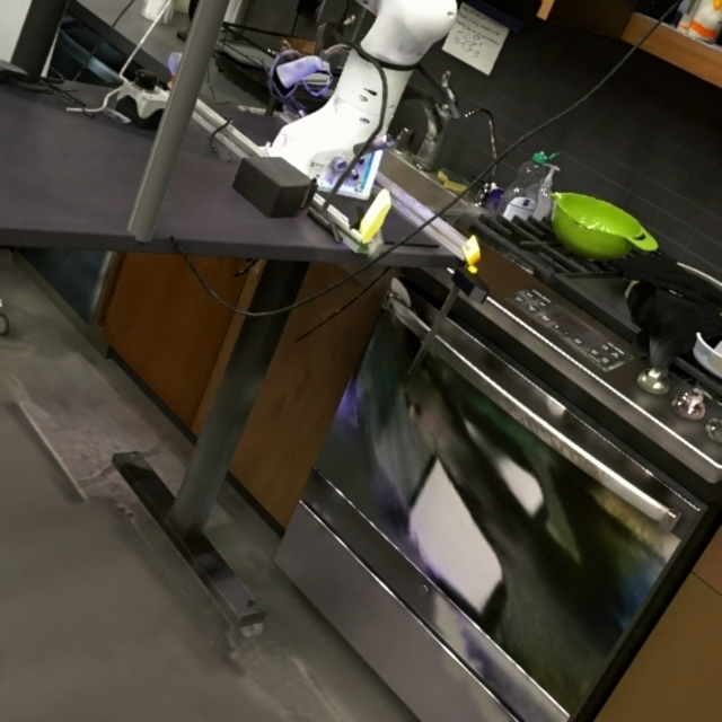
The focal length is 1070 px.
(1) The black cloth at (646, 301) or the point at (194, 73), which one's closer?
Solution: the point at (194, 73)
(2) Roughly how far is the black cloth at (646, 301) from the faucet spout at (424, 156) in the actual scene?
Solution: about 0.95 m
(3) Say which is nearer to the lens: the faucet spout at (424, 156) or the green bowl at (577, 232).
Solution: the green bowl
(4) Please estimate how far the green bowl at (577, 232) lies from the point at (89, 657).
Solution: about 1.26 m
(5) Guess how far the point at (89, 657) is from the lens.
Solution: about 2.07 m
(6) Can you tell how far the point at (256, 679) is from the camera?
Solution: about 2.18 m
